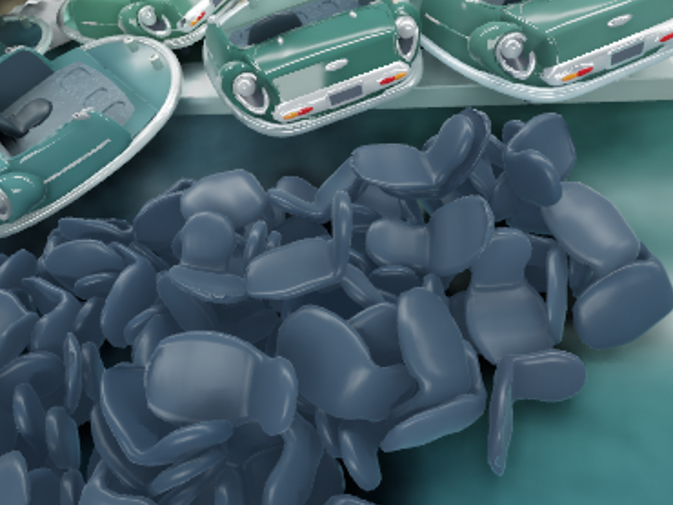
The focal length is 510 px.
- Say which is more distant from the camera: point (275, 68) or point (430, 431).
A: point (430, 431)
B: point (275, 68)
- B: point (275, 68)
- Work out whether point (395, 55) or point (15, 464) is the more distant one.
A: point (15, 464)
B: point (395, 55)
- B: point (395, 55)
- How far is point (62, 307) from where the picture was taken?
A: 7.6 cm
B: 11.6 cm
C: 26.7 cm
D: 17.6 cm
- C: 26.7 cm
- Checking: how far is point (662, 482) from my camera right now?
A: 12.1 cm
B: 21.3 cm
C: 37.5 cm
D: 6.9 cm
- B: 21.3 cm
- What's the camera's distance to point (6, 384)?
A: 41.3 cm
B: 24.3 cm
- B: 24.3 cm
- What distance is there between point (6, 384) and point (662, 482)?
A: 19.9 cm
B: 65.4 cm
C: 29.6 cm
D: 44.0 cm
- C: 29.6 cm
